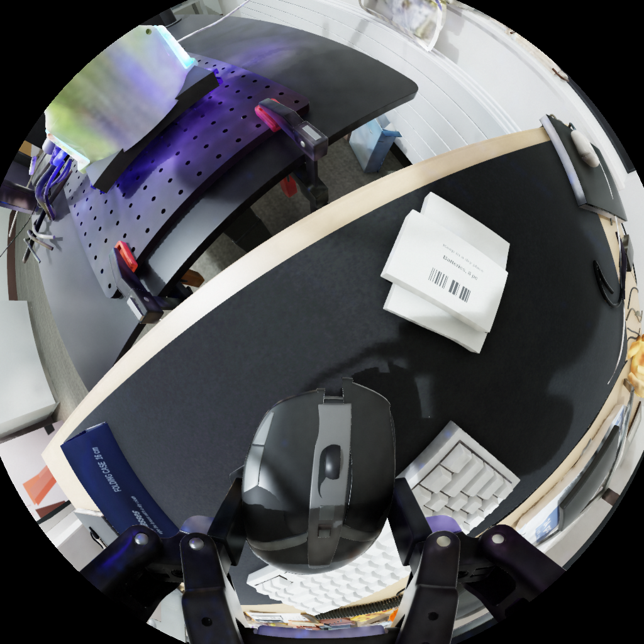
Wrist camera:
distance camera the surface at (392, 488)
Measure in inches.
3.2in.
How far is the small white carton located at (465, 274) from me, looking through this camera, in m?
Close to 0.138m.
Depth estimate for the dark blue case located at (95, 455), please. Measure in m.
About 0.144m from the camera.
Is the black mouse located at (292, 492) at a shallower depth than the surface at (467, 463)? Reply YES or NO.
YES
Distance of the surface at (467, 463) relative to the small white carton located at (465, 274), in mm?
approx 149mm
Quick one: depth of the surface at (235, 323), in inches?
Maybe 6.6in.
